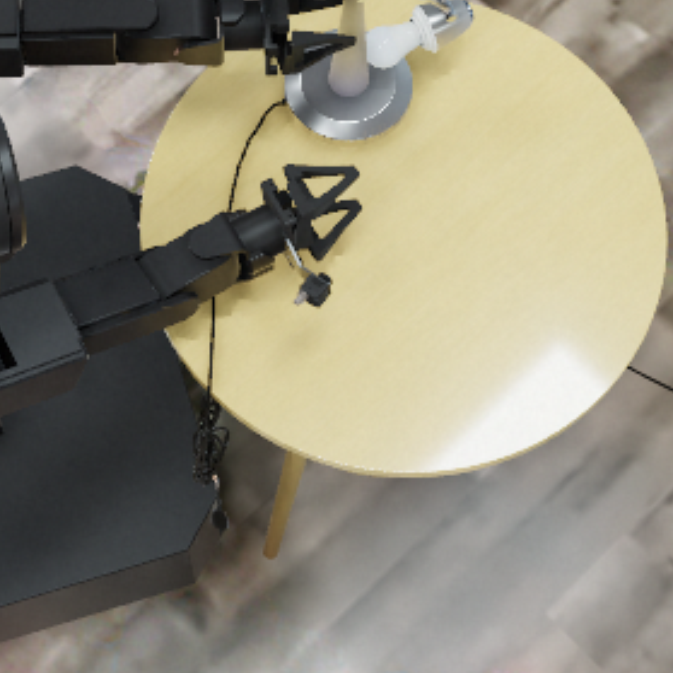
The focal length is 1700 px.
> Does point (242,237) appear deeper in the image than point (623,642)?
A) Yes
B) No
B
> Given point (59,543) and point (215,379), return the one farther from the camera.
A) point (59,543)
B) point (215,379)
A
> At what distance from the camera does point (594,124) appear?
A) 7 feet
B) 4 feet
A
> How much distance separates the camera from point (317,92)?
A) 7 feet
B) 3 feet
A
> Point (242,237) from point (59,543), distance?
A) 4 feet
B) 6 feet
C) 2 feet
C
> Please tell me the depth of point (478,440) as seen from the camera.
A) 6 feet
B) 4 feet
A
